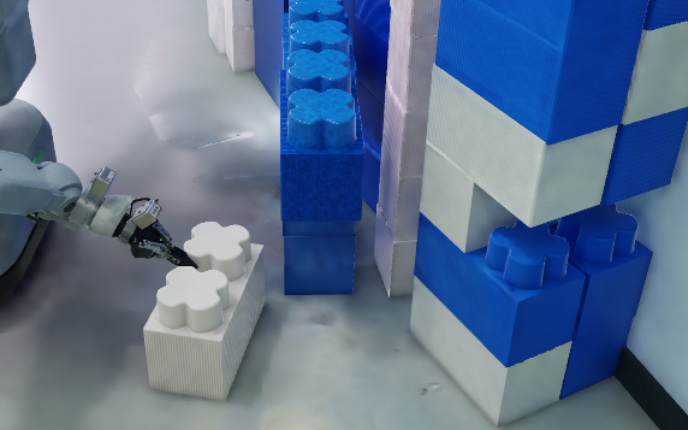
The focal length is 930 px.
[INFO] lens-to-spot at pixel (67, 274) distance: 2.05 metres.
[INFO] depth excess of the spot at pixel (0, 310) over the white block at pixel (202, 322): 0.28 metres.
[INFO] closest to lens, the blue block at pixel (332, 188) or the spot at pixel (137, 12): The blue block at pixel (332, 188).
[INFO] camera depth of the spot at pixel (347, 381): 1.81 metres.
[INFO] the spot at pixel (331, 424) camera distance: 1.72 metres.
